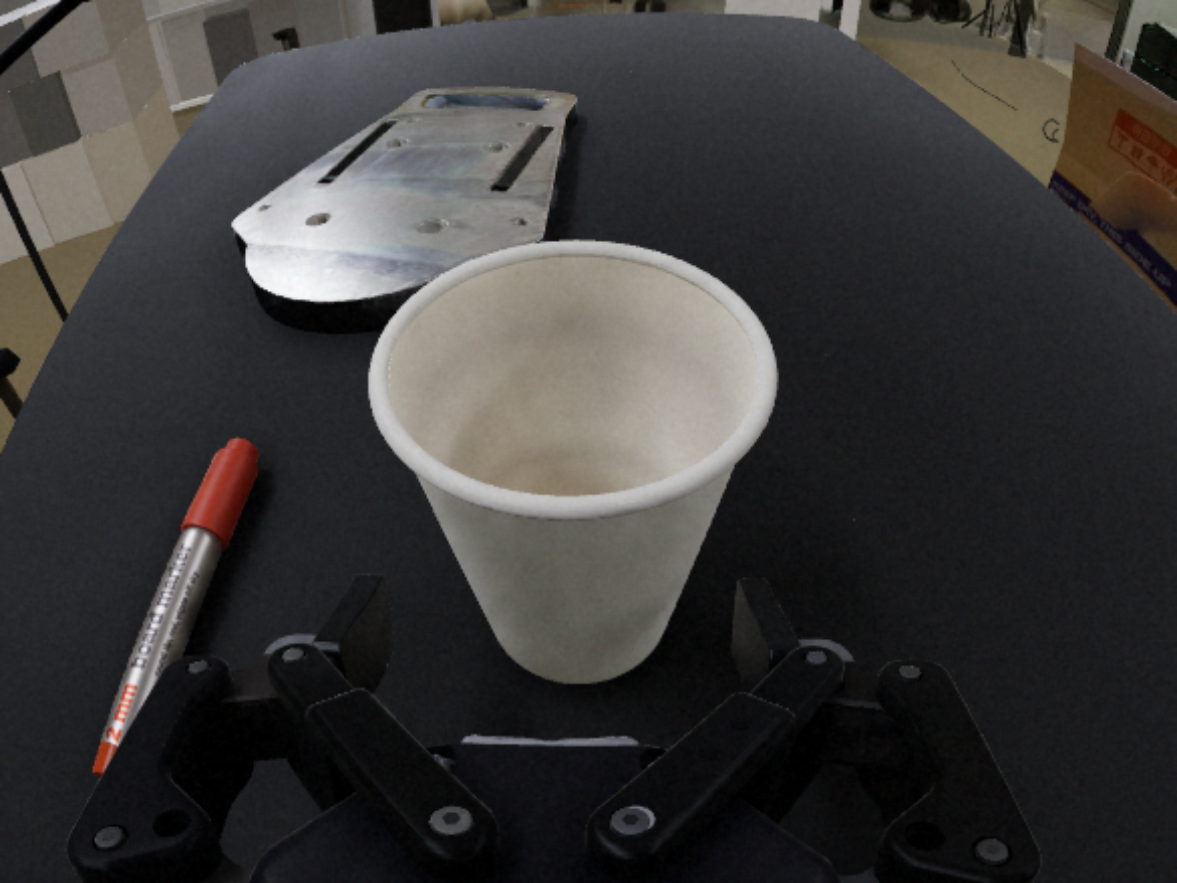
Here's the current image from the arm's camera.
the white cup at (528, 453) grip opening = 82 mm
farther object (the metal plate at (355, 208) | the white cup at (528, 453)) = the metal plate
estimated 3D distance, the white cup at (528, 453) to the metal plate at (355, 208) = 232 mm
